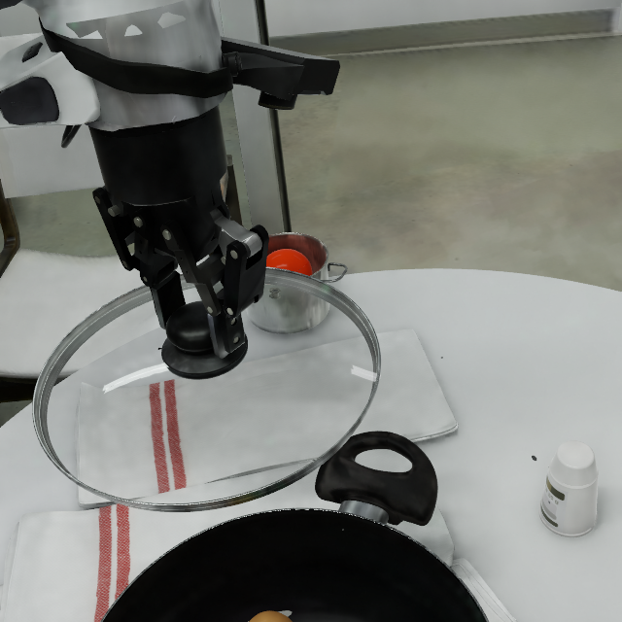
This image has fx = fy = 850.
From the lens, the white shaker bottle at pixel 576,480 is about sixty-two centimetres away.
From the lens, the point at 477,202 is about two hundred thirty-nine centimetres away.
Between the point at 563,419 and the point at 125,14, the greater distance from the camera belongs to the point at 563,419.
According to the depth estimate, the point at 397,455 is seventy-three centimetres from the camera.
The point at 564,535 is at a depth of sixty-five centimetres.
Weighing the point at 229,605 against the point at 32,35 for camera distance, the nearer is the point at 229,605.
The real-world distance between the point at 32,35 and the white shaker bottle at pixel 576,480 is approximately one hundred thirty-seven centimetres.
